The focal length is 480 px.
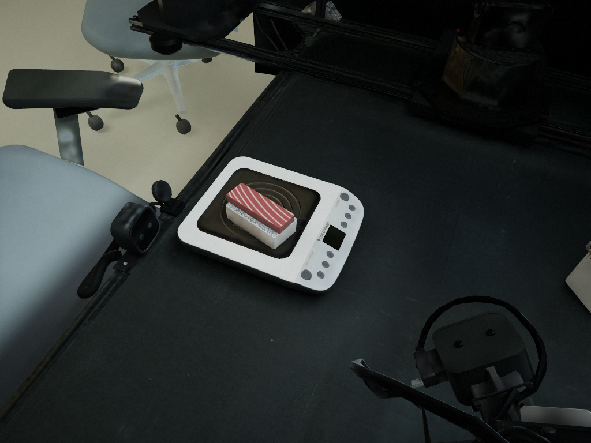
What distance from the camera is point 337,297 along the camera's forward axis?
1.704 ft

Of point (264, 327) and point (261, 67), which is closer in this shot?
point (264, 327)

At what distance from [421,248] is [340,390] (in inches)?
8.02

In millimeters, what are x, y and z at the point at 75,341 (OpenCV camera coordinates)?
(-214, 117, 470)

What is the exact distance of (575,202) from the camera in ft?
2.09

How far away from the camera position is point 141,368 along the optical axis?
45.6cm

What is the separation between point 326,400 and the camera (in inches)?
17.50

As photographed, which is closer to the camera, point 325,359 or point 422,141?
point 325,359

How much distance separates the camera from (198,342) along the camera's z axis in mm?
476

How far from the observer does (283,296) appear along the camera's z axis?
1.696ft

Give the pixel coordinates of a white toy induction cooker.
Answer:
[336, 233]

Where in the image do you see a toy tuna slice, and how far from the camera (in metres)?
[246,199], 0.519 metres

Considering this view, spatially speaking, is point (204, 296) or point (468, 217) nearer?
point (204, 296)

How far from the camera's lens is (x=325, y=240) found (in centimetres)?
53.0

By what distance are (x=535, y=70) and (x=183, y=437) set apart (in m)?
0.65

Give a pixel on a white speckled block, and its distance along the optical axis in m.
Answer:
(258, 231), 0.512 m

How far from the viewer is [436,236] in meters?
0.58

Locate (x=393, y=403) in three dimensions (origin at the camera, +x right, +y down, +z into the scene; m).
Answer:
(0.091, 0.168, 0.445)

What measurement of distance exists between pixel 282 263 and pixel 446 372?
0.813ft

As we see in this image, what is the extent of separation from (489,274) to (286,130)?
342mm
